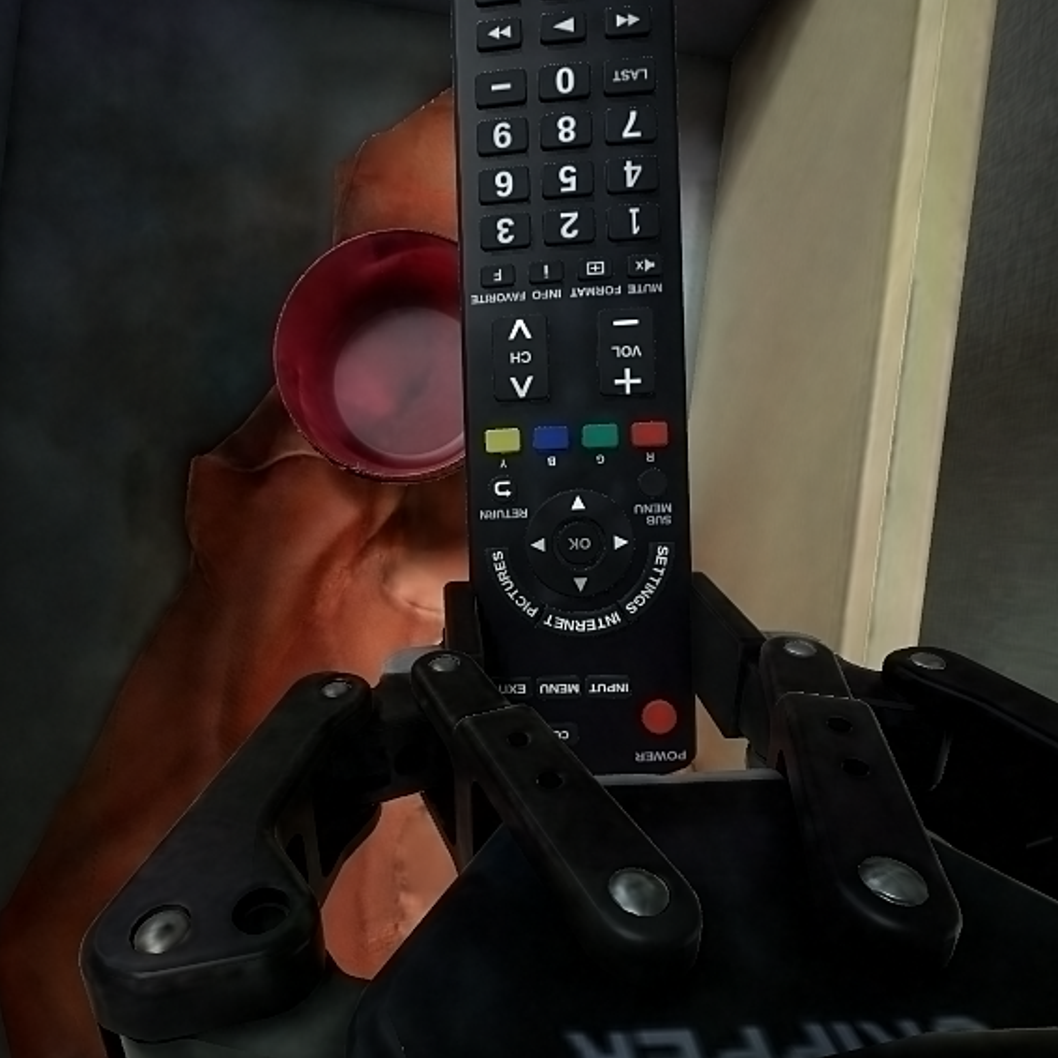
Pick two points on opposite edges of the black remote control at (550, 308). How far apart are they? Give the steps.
Actual size ~ 4.9 cm
Edge pixels: (459, 311), (683, 304)
Apparent size = sqrt((683 - 459)**2 + (311 - 304)**2) = 224 px
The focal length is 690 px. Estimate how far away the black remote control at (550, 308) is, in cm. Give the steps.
Depth = focal length * actual size / apparent size = 690 * 4.9 / 224 = 15.1 cm
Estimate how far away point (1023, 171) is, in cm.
69.2
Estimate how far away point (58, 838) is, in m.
0.39
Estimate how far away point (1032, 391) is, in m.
0.65
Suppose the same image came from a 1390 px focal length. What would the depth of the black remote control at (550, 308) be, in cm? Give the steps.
Depth = focal length * actual size / apparent size = 1390 * 4.9 / 224 = 30.4 cm
